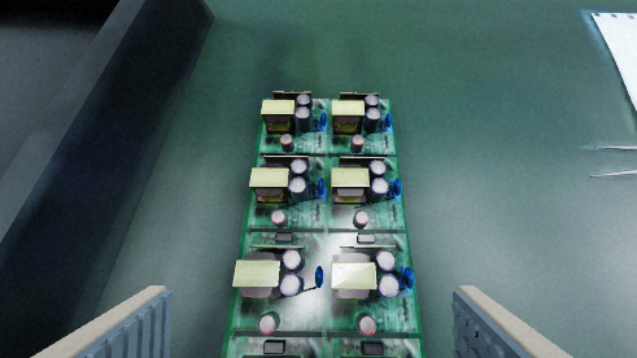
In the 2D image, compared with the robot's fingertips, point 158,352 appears lower.
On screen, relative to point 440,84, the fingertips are lower.
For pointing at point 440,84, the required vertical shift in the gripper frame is up.
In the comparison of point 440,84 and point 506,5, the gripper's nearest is point 440,84.
